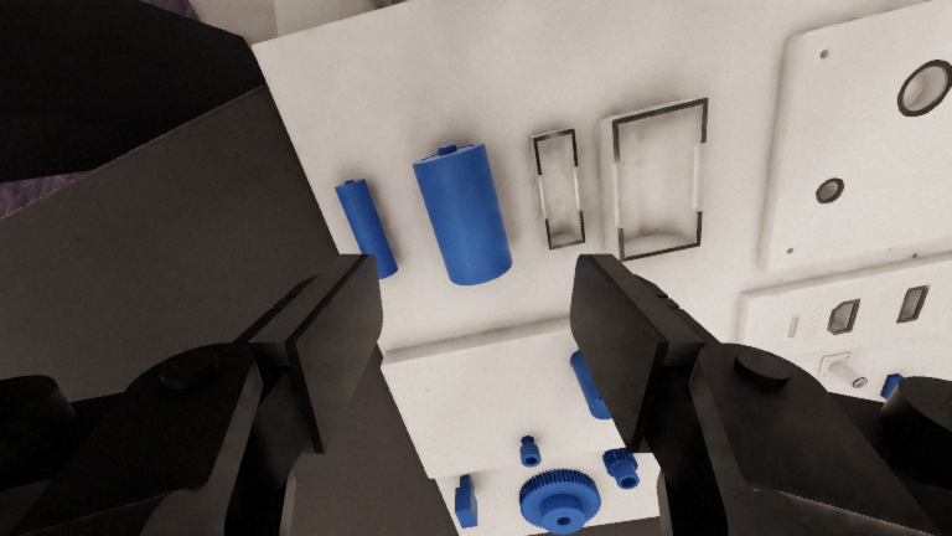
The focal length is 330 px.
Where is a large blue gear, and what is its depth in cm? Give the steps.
Location: (549, 493)
Endpoints: (519, 501), (601, 501)
Size in the image = 601 − 519 = 82 px
Actual size ≈ 6.3 cm
Distance = focal length × actual size ÷ size in the image = 330 × 6.3 ÷ 82 = 25.4 cm
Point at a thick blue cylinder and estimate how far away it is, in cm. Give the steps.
Location: (444, 178)
Endpoints: (445, 146), (489, 280)
Size in the image = √((489 − 445)² + (280 − 146)²) = 141 px
Actual size ≈ 6.1 cm
Distance = focal length × actual size ÷ size in the image = 330 × 6.1 ÷ 141 = 14.3 cm
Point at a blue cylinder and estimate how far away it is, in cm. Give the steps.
Location: (371, 222)
Endpoints: (348, 180), (388, 276)
Size in the image = √((388 − 348)² + (276 − 180)²) = 104 px
Actual size ≈ 5.0 cm
Distance = focal length × actual size ÷ size in the image = 330 × 5.0 ÷ 104 = 15.9 cm
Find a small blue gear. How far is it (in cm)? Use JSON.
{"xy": [627, 479], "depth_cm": 24.0}
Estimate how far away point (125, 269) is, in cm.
19.2
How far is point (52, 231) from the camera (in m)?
0.182
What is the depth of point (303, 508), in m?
0.284
